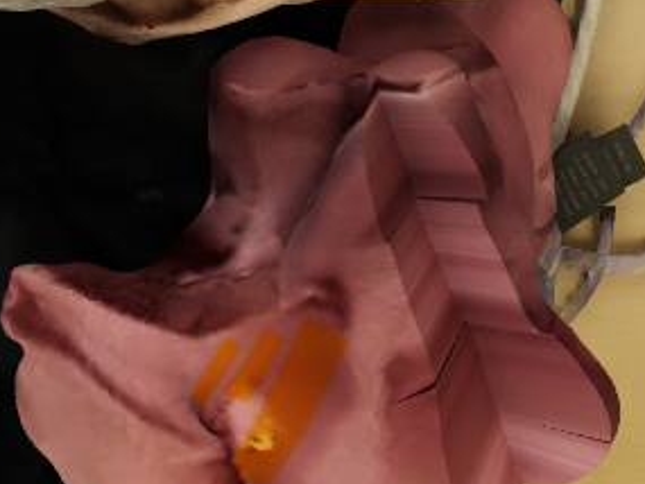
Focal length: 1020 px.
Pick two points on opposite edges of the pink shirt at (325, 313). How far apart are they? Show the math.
True size ≈ 16.0 cm
Opposite edges: (61, 477), (554, 172)
Size in pixels = √((554 - 61)² + (477 - 172)²) = 580 px
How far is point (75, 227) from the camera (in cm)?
26.9
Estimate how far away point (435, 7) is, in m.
0.268
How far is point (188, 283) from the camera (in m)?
0.247
